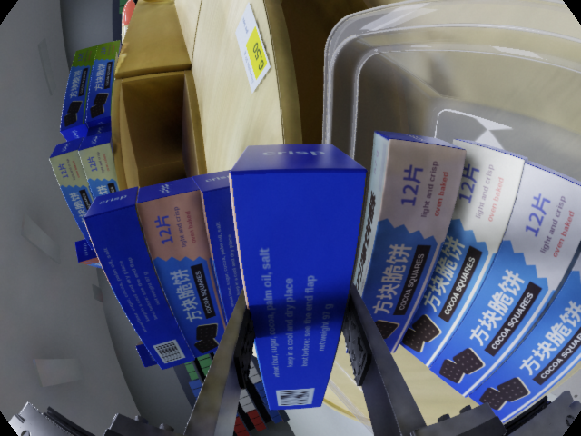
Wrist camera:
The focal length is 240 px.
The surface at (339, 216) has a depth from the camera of 8.4 centimetres.
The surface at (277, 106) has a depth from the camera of 14.5 centimetres.
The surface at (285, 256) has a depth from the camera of 9.0 centimetres.
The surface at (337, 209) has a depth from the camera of 8.3 centimetres.
